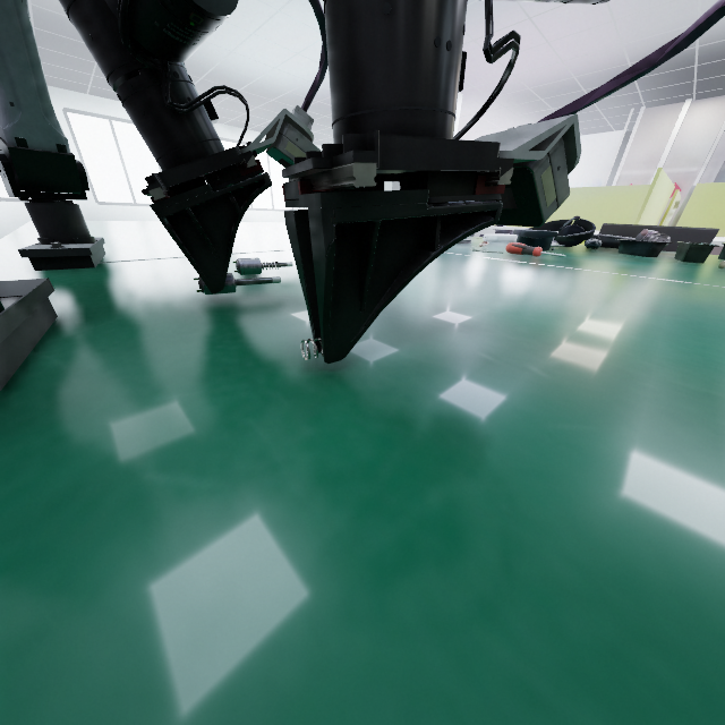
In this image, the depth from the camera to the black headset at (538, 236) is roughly eighty-three centimetres.
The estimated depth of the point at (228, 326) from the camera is twenty-three centimetres.
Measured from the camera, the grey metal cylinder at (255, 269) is forty-one centimetres away.
